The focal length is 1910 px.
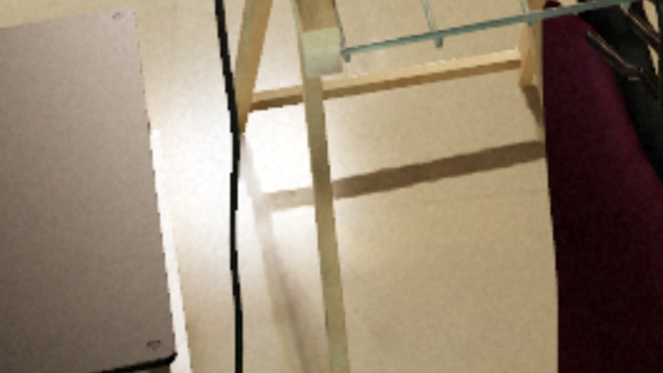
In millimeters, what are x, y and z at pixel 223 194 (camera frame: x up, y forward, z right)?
(-9, 2391, -133)

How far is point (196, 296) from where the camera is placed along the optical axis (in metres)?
2.260

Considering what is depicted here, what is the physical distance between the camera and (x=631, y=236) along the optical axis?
125.4 cm

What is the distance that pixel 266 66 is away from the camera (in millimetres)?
2575

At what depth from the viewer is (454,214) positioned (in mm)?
2318

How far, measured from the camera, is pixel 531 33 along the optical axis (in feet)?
6.273

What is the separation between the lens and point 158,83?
257.1cm

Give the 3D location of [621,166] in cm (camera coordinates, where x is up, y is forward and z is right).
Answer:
(1.3, 123.9, 18.9)

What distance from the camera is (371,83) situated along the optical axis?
2.385 m

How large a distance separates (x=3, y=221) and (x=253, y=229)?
48.4 cm

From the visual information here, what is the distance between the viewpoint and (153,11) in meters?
2.696

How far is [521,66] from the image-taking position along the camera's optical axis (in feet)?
7.883

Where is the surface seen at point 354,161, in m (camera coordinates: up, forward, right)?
(0.031, 2.411, 0.028)
